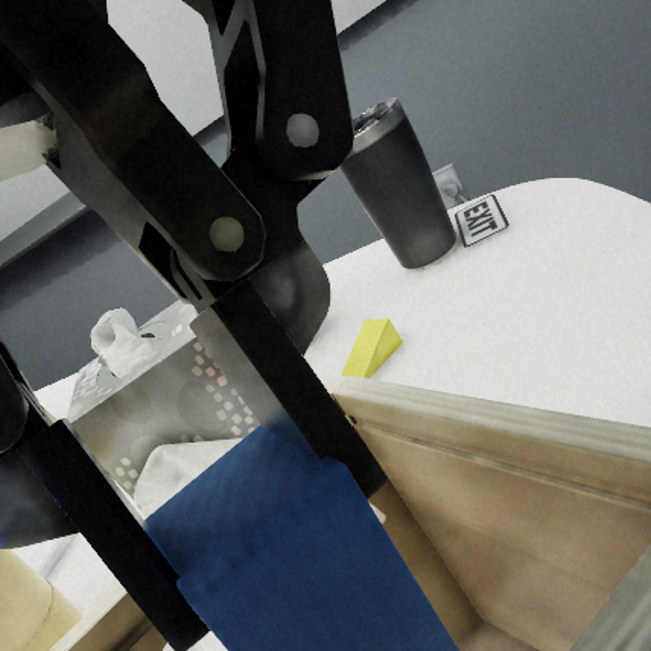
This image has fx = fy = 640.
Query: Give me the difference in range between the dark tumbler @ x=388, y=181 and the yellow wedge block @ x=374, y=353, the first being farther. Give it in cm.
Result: 8.1 cm
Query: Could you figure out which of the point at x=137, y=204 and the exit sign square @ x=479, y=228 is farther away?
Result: The exit sign square @ x=479, y=228
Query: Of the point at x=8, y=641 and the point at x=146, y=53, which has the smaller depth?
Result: The point at x=8, y=641
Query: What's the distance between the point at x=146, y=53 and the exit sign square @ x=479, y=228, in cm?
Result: 141.0 cm
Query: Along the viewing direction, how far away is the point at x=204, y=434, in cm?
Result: 42.9 cm
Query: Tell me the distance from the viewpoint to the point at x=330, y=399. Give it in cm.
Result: 9.6 cm
